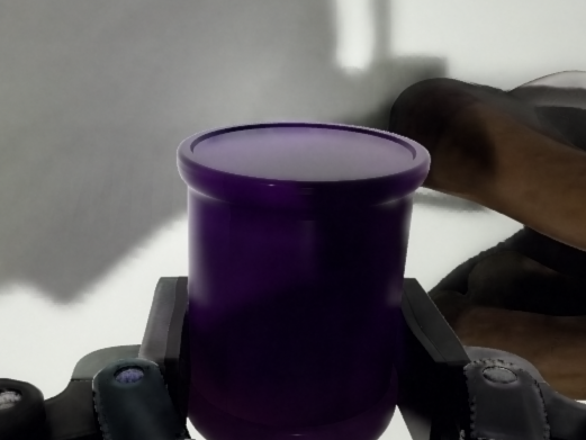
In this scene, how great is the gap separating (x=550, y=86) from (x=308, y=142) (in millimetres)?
125

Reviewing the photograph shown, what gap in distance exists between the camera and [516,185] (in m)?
0.18

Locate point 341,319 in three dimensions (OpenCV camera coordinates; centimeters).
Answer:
(0.8, 1.7, 11.1)

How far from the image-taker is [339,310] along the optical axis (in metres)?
0.11

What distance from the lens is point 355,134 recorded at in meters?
0.14

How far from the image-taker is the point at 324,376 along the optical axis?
0.11 meters

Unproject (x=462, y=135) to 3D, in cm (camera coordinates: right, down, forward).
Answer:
(4.8, -2.4, 19.1)

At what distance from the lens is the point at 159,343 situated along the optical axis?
113mm

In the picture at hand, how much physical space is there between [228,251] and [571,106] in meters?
0.15

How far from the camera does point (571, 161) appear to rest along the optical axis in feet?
0.59

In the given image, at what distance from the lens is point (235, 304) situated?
111 mm

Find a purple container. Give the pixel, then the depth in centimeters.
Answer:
[300,314], 10.9 centimeters

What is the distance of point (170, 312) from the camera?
125 mm
